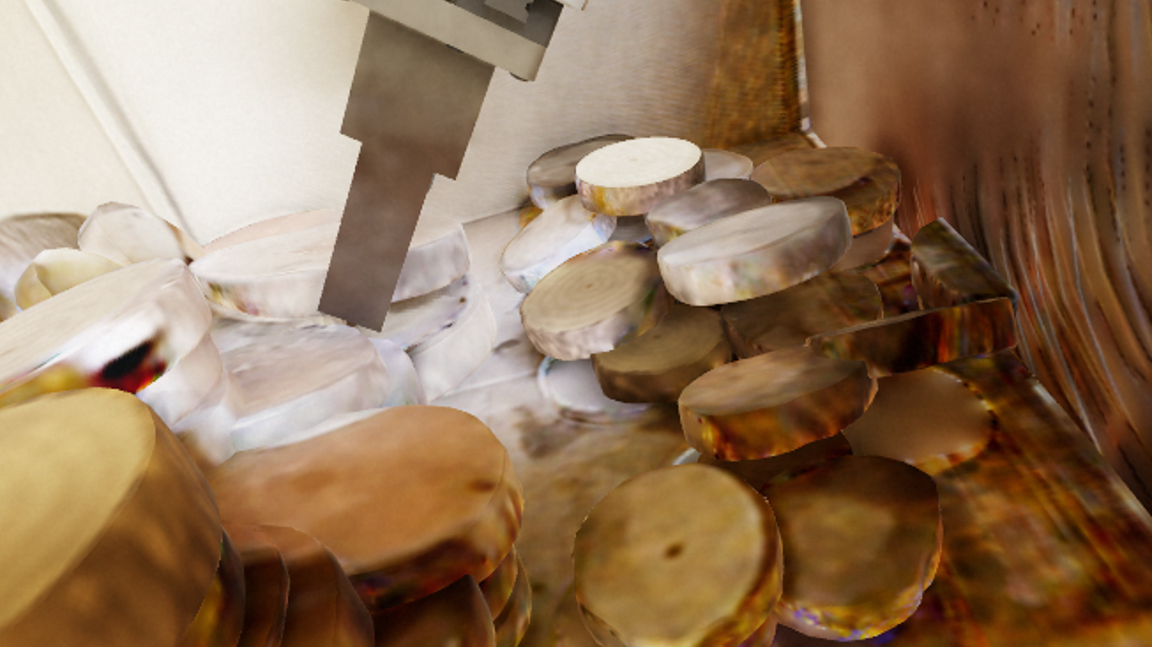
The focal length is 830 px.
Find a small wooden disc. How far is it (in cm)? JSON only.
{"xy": [684, 541], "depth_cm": 13.3}
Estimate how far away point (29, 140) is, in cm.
25.1
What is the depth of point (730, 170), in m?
0.251
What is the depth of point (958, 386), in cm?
17.7
